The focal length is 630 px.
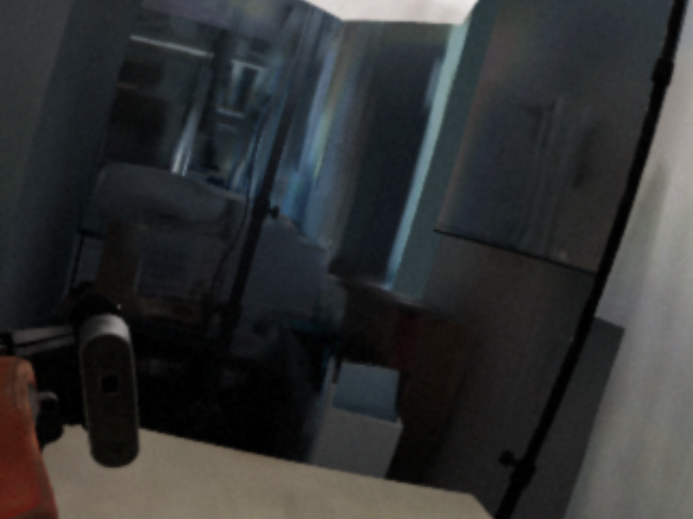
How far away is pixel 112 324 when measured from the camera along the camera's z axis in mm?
268

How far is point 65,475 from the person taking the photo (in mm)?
613

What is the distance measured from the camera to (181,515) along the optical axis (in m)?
0.62

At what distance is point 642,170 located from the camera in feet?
2.85

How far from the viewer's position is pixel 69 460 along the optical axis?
2.130 ft

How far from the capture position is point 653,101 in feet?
2.81

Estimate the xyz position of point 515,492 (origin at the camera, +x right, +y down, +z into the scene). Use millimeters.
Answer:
(279, 366, 938)

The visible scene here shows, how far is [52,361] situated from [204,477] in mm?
515

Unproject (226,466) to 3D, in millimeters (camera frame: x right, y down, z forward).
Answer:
(-156, 269, 777)

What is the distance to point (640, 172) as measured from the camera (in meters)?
0.87

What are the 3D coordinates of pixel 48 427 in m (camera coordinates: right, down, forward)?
(-0.123, 0.068, 0.232)

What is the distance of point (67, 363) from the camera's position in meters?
0.27

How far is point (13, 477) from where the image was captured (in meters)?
0.15
